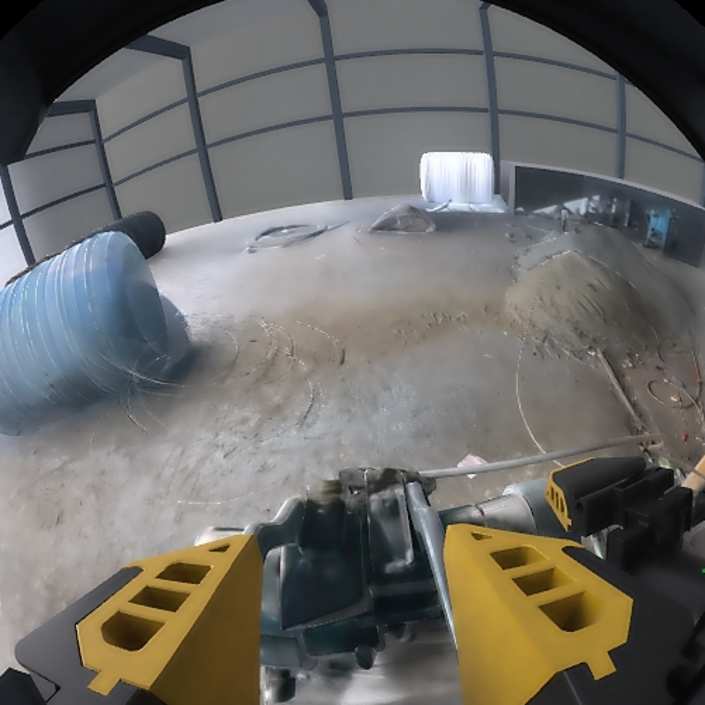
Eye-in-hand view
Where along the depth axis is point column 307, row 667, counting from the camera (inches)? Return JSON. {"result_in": 6}
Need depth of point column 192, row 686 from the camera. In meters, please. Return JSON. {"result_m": 0.03}
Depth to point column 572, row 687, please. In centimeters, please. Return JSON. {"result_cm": 2}
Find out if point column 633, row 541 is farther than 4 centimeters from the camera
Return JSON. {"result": true}
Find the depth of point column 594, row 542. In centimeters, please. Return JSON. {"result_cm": 89}
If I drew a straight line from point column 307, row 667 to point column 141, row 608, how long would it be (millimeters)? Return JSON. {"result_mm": 205}
